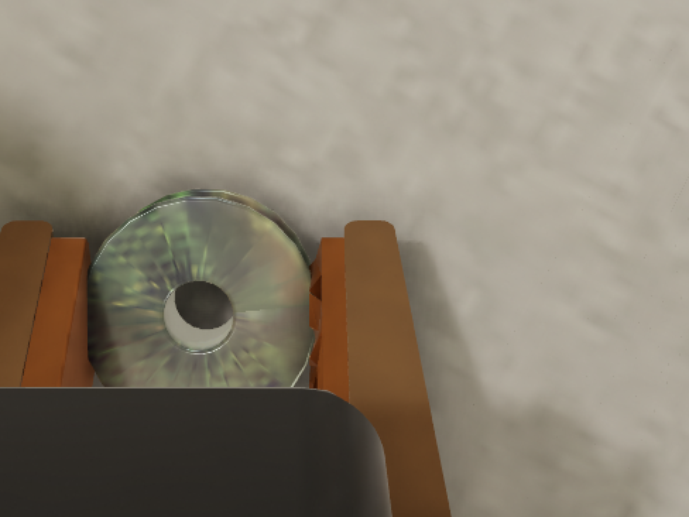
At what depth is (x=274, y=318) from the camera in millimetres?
120

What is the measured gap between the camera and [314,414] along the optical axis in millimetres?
47

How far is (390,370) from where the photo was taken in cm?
10.8

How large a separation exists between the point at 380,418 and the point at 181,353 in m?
0.02

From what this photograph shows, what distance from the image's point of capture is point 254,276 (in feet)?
0.39

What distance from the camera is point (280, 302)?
0.12m

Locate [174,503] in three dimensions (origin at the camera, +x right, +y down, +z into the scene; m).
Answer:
(-0.005, 0.007, 0.041)

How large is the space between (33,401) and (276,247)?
0.237ft

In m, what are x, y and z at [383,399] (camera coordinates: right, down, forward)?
(0.003, 0.011, 0.106)

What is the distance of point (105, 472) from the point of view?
0.141 ft

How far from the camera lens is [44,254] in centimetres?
11.7

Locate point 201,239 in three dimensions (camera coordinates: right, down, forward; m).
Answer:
(-0.012, -0.002, 0.119)

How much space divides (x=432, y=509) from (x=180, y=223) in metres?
0.04

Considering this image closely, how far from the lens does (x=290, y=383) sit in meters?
0.12

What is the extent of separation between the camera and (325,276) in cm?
11.7
